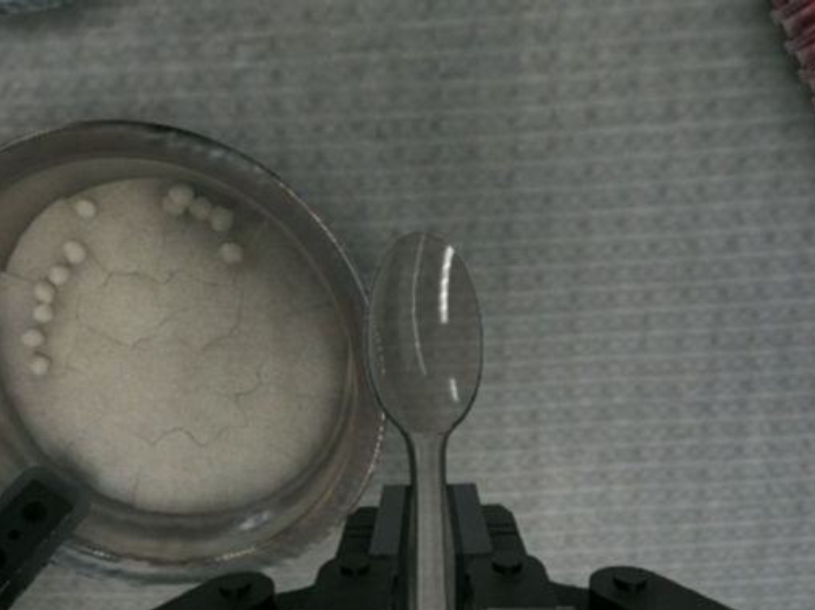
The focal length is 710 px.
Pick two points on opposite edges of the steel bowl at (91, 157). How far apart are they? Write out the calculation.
True size: about 13.5 cm
Opposite edges: (104, 119), (171, 589)
Size in the image = sqrt((171 - 104)^2 + (589 - 119)^2) = 475 px
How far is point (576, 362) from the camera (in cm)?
23.3
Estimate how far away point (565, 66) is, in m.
0.20
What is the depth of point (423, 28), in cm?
20.3
